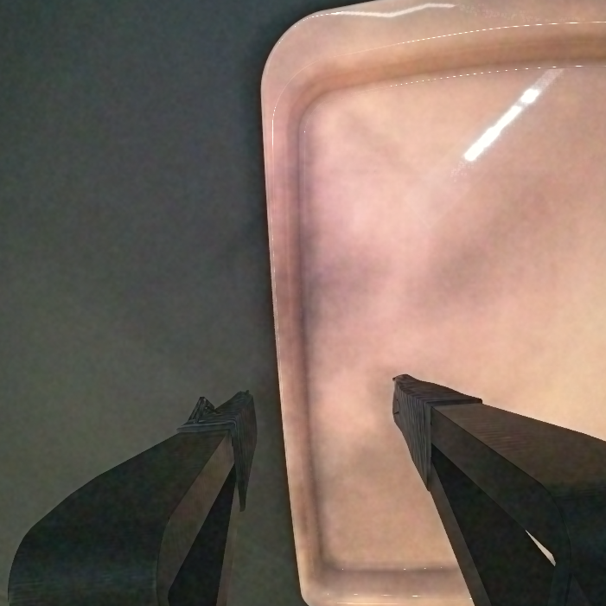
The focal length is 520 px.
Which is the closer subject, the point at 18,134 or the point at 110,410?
the point at 18,134

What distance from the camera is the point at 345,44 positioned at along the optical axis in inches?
4.70

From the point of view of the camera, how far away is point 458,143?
0.14 metres

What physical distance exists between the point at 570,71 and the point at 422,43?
44 millimetres

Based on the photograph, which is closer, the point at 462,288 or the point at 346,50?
the point at 346,50

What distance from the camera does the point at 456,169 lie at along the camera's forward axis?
0.470 feet

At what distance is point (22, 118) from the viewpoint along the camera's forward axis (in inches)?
5.34

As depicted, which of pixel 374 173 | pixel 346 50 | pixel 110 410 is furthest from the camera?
pixel 110 410

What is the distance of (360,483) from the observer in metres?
0.19

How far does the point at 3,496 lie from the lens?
19.1 cm

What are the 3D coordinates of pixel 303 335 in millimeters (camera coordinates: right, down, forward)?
(0, 10, 163)

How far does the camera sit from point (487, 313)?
0.16 meters

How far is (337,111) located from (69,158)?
7.3cm

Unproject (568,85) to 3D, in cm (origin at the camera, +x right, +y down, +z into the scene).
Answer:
(6.9, -5.7, 13.5)

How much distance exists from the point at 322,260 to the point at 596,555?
103mm

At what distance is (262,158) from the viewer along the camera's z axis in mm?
142

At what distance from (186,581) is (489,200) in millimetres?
122

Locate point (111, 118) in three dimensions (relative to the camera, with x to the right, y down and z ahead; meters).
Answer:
(-0.051, -0.049, 0.136)

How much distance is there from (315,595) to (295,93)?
183 millimetres

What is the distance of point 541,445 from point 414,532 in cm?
13.6

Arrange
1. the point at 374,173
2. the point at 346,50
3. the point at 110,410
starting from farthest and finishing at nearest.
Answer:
the point at 110,410 > the point at 374,173 > the point at 346,50

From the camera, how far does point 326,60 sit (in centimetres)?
12.1

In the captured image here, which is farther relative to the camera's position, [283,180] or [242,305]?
[242,305]
